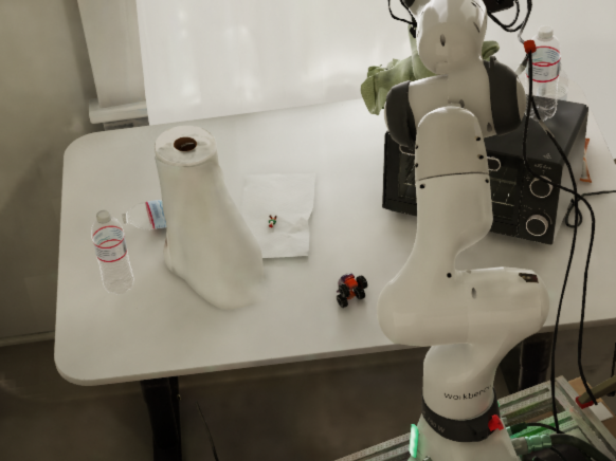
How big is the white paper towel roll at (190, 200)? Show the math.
Physical span ≈ 37.4 cm
Edges: (162, 133), (235, 308)
Span in pixels = √((235 - 162)² + (308 - 133)²) = 190 px
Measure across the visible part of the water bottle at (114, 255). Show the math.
Physical span ≈ 6.2 cm
Edges: (97, 259), (127, 253)
Span in pixels = √((127 - 97)² + (259 - 253)²) = 31 px
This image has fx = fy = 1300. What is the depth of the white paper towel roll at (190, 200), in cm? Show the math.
Depth = focal length · physical span / span in pixels = 1300 · 37.4 / 190 = 255.9 cm
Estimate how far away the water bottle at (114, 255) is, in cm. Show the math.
Depth = focal length · physical span / span in pixels = 1300 · 6.2 / 31 = 260.0 cm
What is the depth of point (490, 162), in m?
2.48
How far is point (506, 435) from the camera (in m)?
2.08
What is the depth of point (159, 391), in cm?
309.8
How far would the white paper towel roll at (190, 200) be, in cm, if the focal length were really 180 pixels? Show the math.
Depth = focal length · physical span / span in pixels = 180 · 37.4 / 190 = 35.4 cm
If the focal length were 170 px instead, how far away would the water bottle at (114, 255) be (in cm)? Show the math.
Depth = focal length · physical span / span in pixels = 170 · 6.2 / 31 = 34.0 cm
